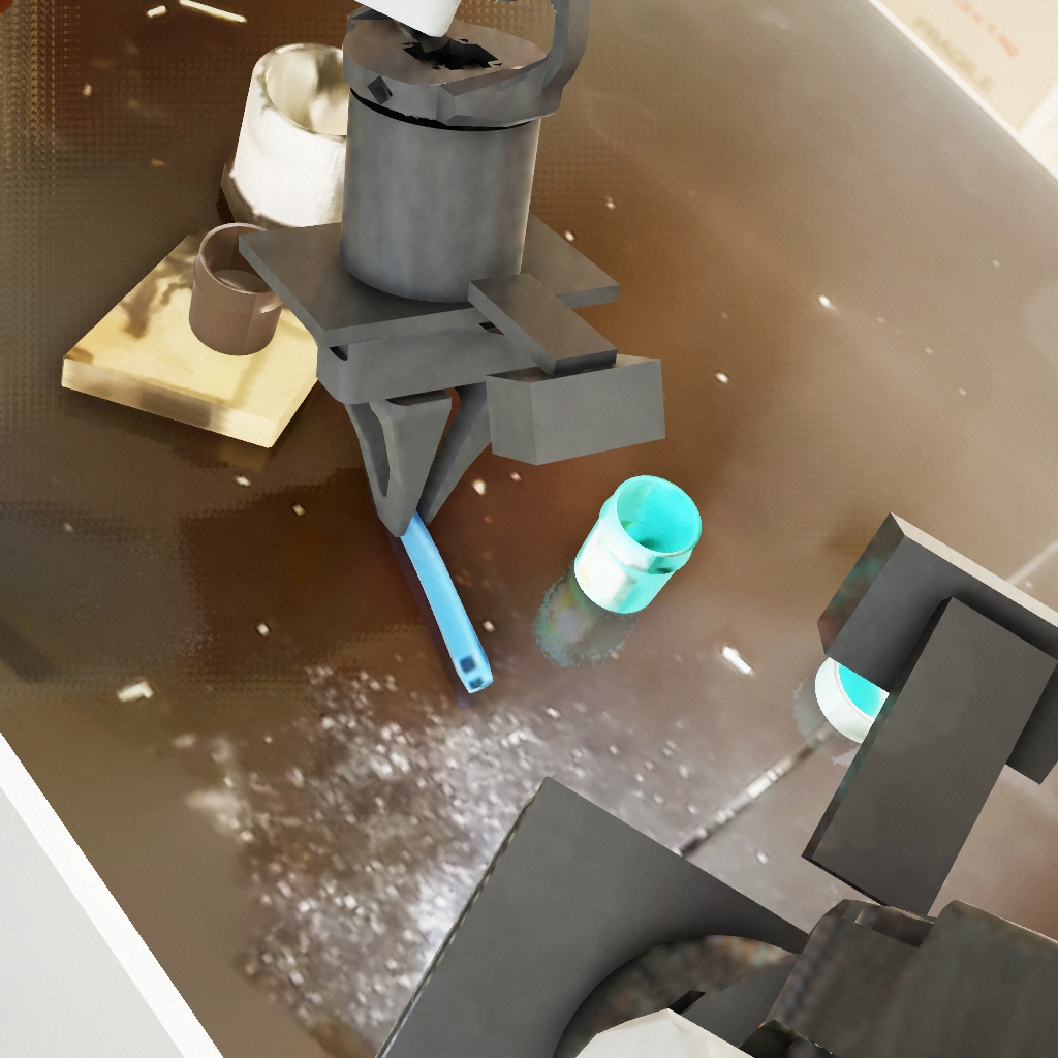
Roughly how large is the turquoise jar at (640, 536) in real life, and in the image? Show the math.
True span ≈ 5.1 cm
Opposite edges: (587, 596), (682, 490)
Span in pixels = sqrt((682 - 587)^2 + (596 - 490)^2) = 142 px
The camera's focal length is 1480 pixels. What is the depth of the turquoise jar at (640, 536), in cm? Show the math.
Depth = focal length * true span / span in pixels = 1480 * 5.1 / 142 = 53.2 cm
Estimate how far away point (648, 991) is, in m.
0.210
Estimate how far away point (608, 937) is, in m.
0.239
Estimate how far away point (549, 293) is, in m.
0.425
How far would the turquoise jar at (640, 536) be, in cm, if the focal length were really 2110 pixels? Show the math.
Depth = focal length * true span / span in pixels = 2110 * 5.1 / 142 = 75.8 cm
